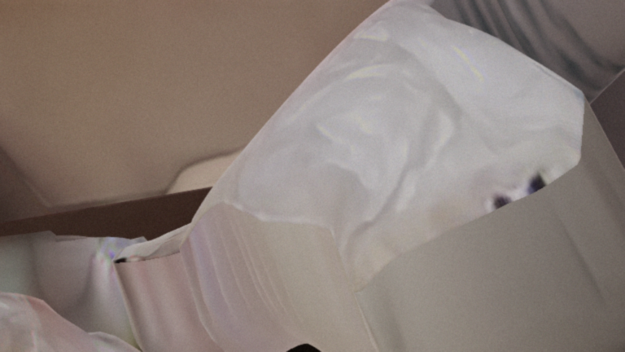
Operator: what is distance of the point at x=421, y=8 to the camera
Round it.
Robot: 1.6 meters
Operator: i need the depth for the point at x=232, y=231
Round it.
Robot: 1.6 meters
Operator: what is distance of the point at x=478, y=100 to the camera
Round it.
Robot: 1.5 meters
Operator: Tell me the distance from the camera to the point at x=158, y=327. Round it.
Robot: 2.0 meters
Operator: Does the camera see the point at x=115, y=285 from a shorter distance than the point at x=431, y=277? True or false?
Robot: false
Operator: Depth estimate for the point at x=327, y=59, please. Round it.
Robot: 1.6 meters
